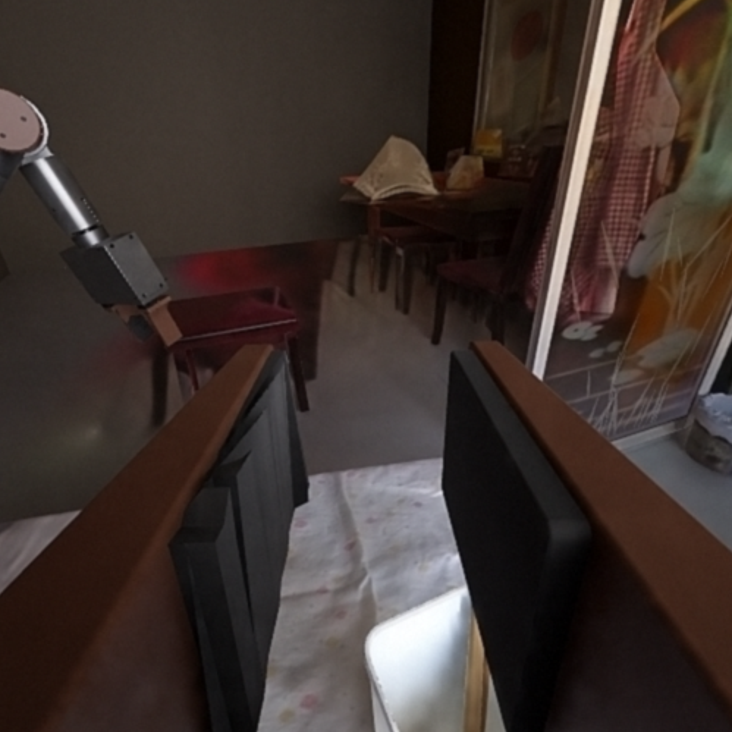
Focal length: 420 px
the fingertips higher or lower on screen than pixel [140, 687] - Higher
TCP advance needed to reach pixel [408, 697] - 0.07 metres
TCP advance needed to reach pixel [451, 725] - 0.08 metres
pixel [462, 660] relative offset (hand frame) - Right by 0.05 metres, down by 0.19 metres, forward by 0.08 metres
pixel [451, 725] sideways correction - Right by 0.05 metres
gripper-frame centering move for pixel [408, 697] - Right by 0.02 metres, down by 0.20 metres
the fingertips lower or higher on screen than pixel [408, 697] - Higher
